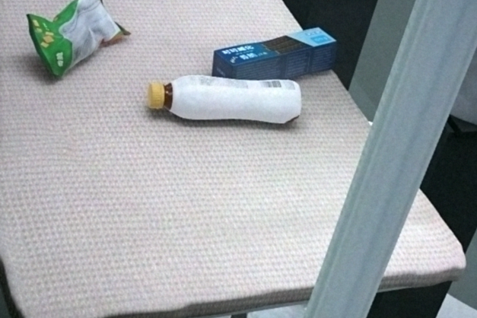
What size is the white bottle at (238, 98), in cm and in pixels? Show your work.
Real span ≈ 19.6 cm
Opposite edges: (164, 95), (301, 102)
Span in the image = √((301 − 164)² + (102 − 95)²) = 137 px
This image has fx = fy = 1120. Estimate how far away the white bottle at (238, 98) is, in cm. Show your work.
Distance = focal length × real span / span in the image = 1120 × 19.6 / 137 = 160.2 cm
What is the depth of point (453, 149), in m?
1.761
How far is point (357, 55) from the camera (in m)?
2.246
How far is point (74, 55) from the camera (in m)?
1.597
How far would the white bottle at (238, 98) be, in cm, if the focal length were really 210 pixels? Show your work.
Distance = focal length × real span / span in the image = 210 × 19.6 / 137 = 30.0 cm
